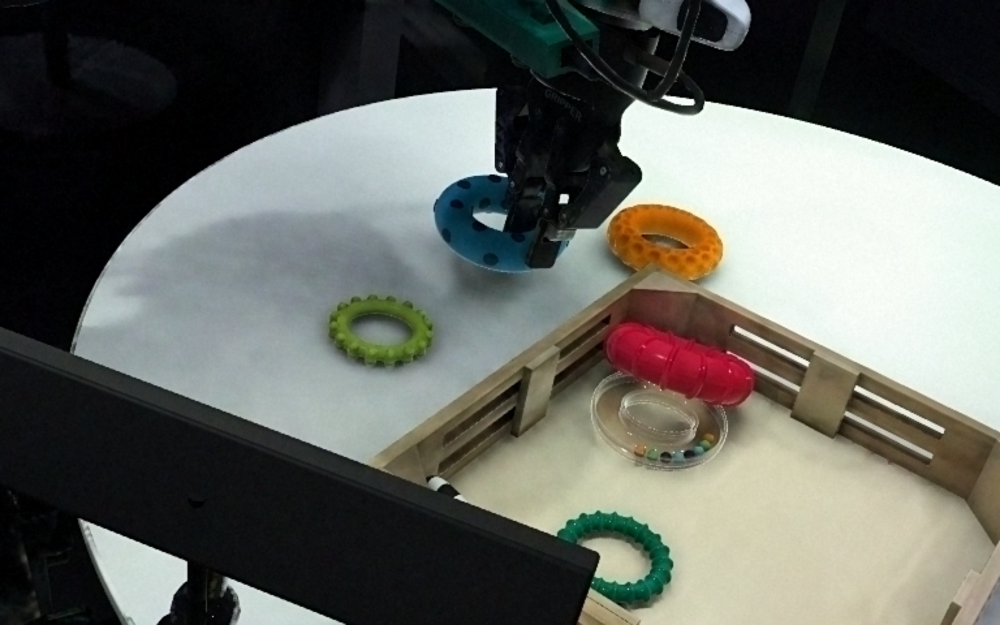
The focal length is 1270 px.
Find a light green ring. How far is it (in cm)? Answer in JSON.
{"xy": [373, 356], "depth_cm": 79.2}
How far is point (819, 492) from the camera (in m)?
0.762
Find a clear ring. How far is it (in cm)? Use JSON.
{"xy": [621, 434], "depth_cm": 74.8}
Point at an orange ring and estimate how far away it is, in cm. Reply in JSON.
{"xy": [623, 236], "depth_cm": 94.6}
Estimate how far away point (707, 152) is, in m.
1.140
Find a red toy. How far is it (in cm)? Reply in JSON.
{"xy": [621, 348], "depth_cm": 77.3}
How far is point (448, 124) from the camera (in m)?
1.103
